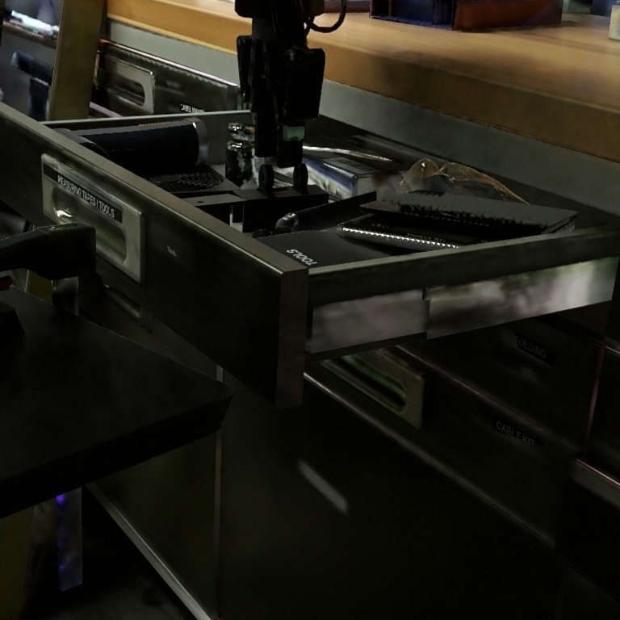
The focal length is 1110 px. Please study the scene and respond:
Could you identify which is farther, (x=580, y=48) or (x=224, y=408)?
(x=580, y=48)

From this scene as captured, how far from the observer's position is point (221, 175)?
43.42 inches

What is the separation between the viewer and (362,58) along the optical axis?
0.994m

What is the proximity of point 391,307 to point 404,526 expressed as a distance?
403 millimetres

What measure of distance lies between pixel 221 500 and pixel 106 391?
824 millimetres

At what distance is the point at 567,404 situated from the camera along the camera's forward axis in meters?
0.832

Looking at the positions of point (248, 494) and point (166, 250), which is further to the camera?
point (248, 494)

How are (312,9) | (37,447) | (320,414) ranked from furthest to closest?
(320,414), (312,9), (37,447)

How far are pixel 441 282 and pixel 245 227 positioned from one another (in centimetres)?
26.2

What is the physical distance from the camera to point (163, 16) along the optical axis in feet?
4.332

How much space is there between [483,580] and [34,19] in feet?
3.432

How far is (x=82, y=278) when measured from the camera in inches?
66.31

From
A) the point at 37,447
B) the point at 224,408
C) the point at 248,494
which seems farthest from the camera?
the point at 248,494

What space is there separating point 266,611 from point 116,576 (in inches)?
22.60

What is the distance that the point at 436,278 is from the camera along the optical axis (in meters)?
0.740

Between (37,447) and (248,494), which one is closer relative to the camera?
(37,447)

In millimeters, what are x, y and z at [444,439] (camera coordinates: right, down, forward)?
(118, 113, 970)

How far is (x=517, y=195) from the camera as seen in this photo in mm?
1087

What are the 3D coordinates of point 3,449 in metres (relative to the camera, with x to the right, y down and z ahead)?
(-0.144, 0.065, 0.520)

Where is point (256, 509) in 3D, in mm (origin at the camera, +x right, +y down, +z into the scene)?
(-63, 236, 1309)

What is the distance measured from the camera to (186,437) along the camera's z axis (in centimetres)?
57.9

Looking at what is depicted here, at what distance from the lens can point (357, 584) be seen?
3.728 feet

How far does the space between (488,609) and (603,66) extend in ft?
1.562
